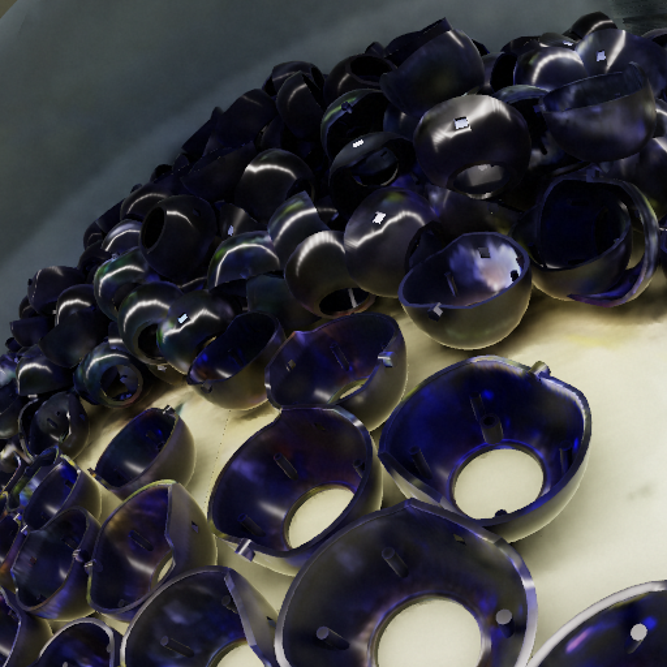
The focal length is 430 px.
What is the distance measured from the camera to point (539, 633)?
0.087 m

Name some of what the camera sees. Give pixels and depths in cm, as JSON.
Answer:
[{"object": "dark blue shell", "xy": [0, 508], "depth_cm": 26.7}]

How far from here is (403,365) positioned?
0.183 metres

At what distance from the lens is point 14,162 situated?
500 mm

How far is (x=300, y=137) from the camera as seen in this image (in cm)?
31.8

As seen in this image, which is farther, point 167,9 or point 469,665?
point 167,9

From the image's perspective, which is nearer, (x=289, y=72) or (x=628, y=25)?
(x=289, y=72)

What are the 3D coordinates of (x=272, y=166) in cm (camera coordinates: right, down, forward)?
(-4.1, -11.6, 27.8)

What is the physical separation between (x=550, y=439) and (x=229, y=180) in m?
0.282

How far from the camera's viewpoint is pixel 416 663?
0.095 m

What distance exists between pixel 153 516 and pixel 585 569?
18.3 centimetres

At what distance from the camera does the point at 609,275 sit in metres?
0.164

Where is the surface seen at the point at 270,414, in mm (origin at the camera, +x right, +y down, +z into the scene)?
(-36, 45, 235)

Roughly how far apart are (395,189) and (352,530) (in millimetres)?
185

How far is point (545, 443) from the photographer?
13.3cm

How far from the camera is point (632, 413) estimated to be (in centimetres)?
12.9

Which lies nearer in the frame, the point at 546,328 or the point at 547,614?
the point at 547,614

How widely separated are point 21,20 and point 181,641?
74.5 cm
